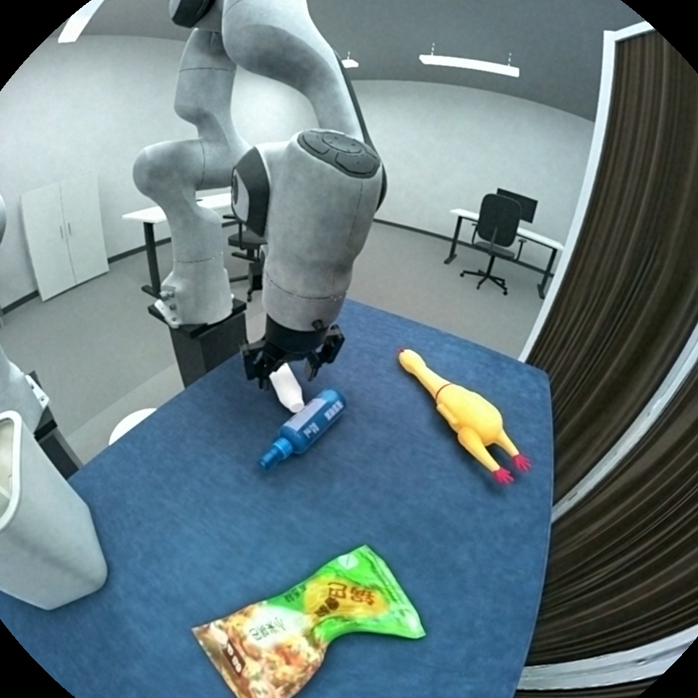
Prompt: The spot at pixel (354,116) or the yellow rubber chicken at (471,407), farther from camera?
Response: the yellow rubber chicken at (471,407)

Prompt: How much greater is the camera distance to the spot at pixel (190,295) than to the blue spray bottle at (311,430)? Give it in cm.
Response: 19.1 centimeters

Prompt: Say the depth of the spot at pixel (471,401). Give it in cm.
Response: 41.7 centimeters

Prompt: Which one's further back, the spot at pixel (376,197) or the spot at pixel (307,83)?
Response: the spot at pixel (307,83)

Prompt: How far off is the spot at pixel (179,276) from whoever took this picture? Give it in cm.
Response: 56.0 centimeters

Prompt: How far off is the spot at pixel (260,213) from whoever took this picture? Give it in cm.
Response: 24.4 centimeters

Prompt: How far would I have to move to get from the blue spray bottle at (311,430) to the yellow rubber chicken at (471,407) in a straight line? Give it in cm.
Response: 22.9 centimeters

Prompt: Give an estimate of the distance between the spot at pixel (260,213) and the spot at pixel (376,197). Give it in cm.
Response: 10.3 centimeters

